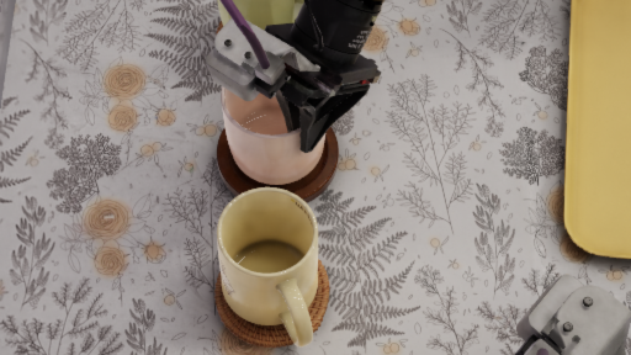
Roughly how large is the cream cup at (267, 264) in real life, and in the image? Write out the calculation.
Physical size ≈ 12.0 cm
Edge pixels: (267, 187), (267, 325)
Apparent size = 325 - 187 = 138 px
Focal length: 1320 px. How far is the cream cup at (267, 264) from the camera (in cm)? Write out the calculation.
Depth = focal length * physical size / apparent size = 1320 * 12.0 / 138 = 114.8 cm
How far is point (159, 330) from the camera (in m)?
1.122
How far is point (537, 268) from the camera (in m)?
1.155
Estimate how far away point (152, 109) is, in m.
1.234
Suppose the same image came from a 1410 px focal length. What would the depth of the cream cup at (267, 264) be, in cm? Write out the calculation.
Depth = focal length * physical size / apparent size = 1410 * 12.0 / 138 = 122.6 cm
